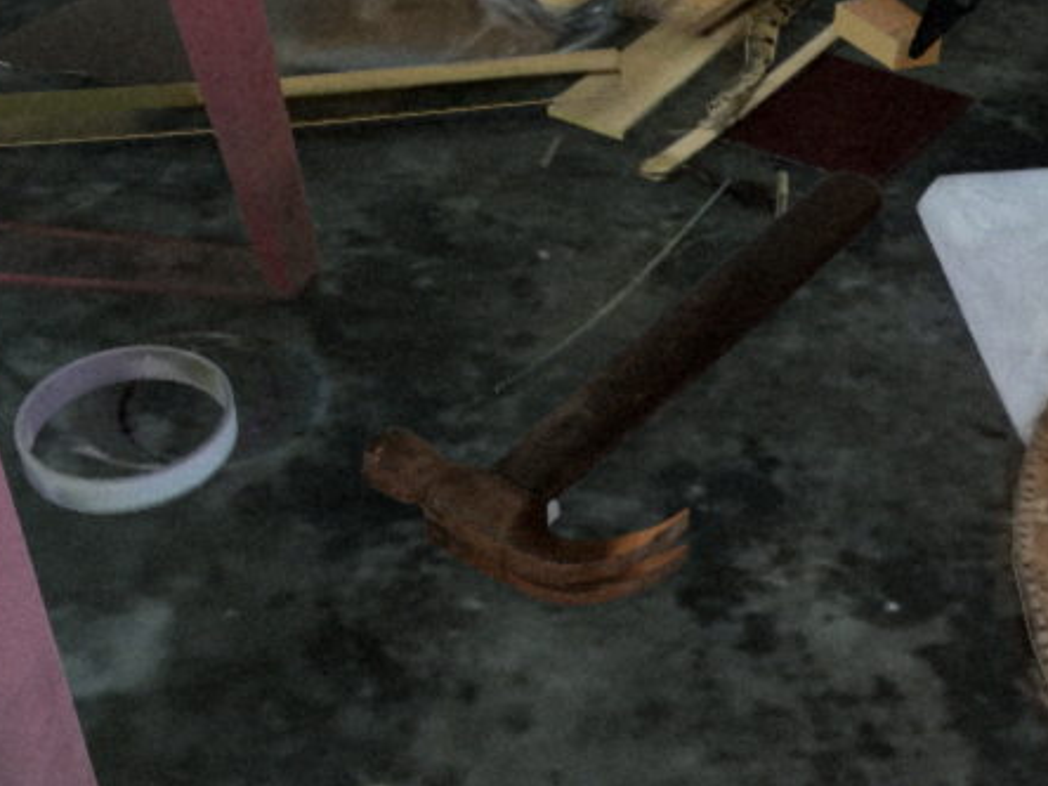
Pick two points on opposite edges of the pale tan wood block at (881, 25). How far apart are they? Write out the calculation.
Real size ≈ 5.7 cm
Opposite edges: (843, 0), (936, 61)
Apparent size = √((936 − 843)² + (61 − 0)²) = 111 px
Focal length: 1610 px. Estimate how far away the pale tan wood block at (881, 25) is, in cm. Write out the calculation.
Depth = focal length × real size ÷ apparent size = 1610 × 5.7 ÷ 111 = 82.7 cm
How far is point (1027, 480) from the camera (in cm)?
66.6
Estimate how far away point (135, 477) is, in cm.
61.9
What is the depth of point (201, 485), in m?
0.640
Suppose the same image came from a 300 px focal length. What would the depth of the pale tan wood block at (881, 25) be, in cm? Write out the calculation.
Depth = focal length × real size ÷ apparent size = 300 × 5.7 ÷ 111 = 15.4 cm
